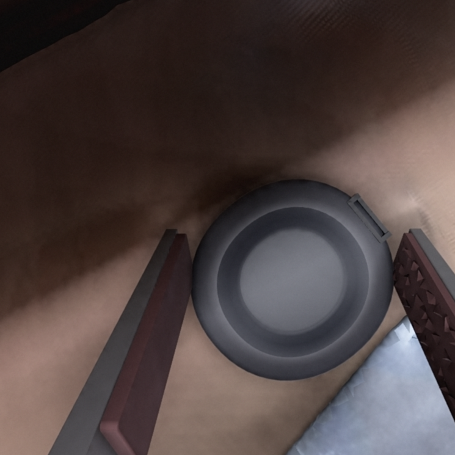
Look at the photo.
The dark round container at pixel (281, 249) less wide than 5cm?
no

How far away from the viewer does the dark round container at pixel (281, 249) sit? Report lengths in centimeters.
about 10.1cm

